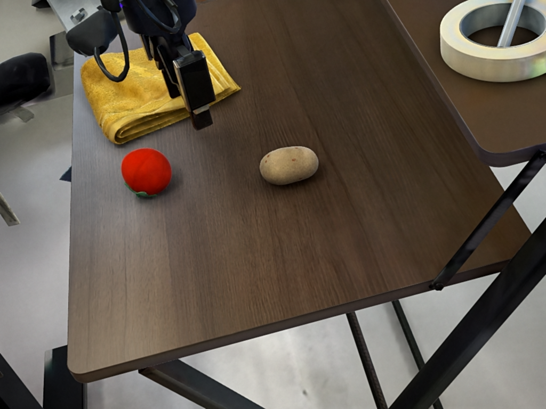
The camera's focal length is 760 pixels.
Prompt: How far away does the red tomato @ [136, 172] sit from the point where this was shot in centimetres?
Response: The red tomato @ [136, 172] sits about 82.6 centimetres away.

Prompt: Of pixel [95, 400] and the beige potato @ [277, 163], which is a longer way from the camera?
Response: I think pixel [95, 400].

Prompt: camera to the marker @ [509, 27] distance pls
I need it in centimetres.
Response: The depth is 69.8 centimetres.

Prompt: Need depth of pixel [296, 301] from the camera. I need it in centimetres.
Response: 70.8 centimetres from the camera.

Prompt: Which one is less deep in the scene, pixel [364, 321] or pixel [203, 273]?
Response: Closer: pixel [203, 273]

Prompt: distance from camera to pixel [519, 3] in centimetres?
Response: The depth is 70.6 centimetres.

